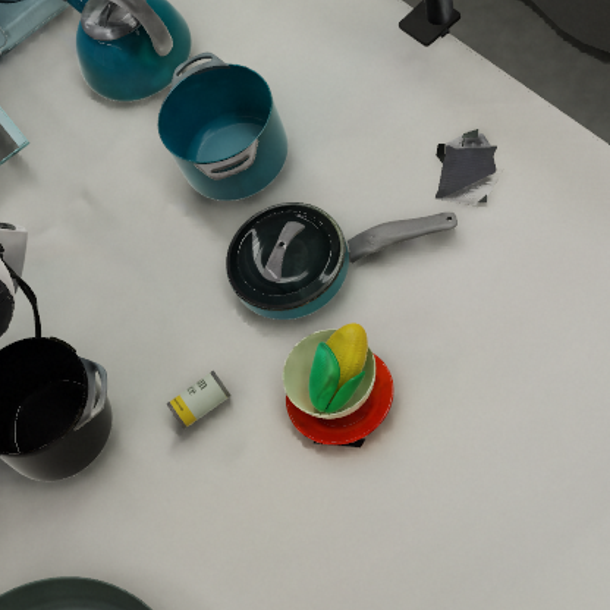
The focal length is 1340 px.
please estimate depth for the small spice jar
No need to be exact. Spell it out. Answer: one hundred nineteen centimetres
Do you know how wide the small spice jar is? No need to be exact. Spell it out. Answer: three centimetres
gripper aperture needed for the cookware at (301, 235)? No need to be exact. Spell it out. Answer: eleven centimetres
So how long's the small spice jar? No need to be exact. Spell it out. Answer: five centimetres
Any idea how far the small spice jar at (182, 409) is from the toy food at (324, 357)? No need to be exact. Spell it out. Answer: fourteen centimetres
